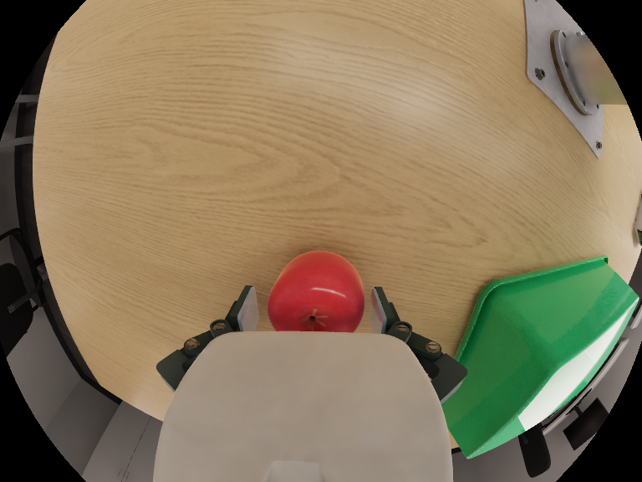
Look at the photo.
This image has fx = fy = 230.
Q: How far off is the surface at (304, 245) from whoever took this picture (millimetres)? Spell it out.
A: Two hundred one millimetres.
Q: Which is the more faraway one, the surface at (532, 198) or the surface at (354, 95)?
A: The surface at (532, 198).
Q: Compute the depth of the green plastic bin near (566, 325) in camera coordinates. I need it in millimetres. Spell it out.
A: One hundred thirty-six millimetres.
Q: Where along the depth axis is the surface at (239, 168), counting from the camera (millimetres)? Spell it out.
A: One hundred seventy-eight millimetres.
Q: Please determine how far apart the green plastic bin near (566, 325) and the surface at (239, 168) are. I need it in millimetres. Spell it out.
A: Three hundred seventy millimetres.
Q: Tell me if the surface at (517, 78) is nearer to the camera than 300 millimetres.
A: Yes.
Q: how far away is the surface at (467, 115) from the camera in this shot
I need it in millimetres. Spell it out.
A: One hundred fifty-seven millimetres.
